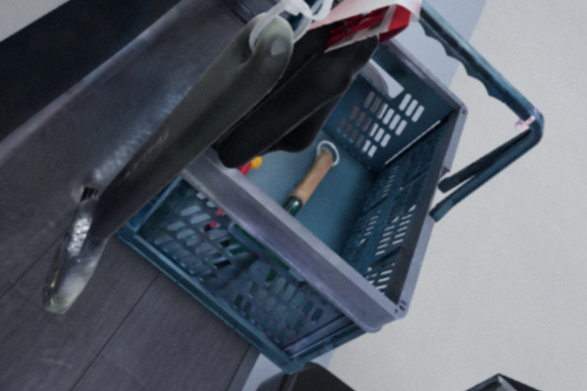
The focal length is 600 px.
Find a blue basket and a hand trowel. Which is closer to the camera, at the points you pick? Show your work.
Blue basket: at (298, 335), depth ~ 49.6 cm
Hand trowel: at (323, 159), depth ~ 66.0 cm
Compare the depths: 49.6 < 66.0
Answer: blue basket
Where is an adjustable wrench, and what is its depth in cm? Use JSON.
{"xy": [243, 82], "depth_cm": 13.5}
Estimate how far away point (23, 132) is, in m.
0.507
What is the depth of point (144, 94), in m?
0.602
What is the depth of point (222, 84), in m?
0.143
